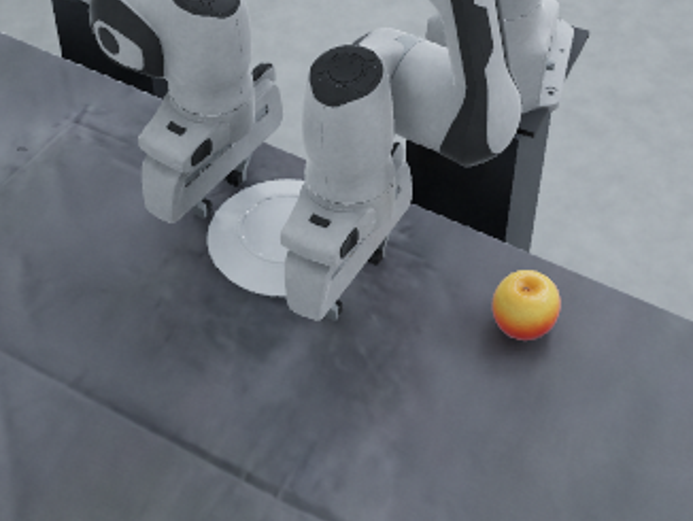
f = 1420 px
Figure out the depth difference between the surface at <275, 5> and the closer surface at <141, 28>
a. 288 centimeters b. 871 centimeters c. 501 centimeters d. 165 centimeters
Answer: d.
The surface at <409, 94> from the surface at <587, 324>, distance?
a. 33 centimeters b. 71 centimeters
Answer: a.
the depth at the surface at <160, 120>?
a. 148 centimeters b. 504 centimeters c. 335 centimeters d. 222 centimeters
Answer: a.
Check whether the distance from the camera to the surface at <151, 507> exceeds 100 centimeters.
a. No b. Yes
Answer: b.
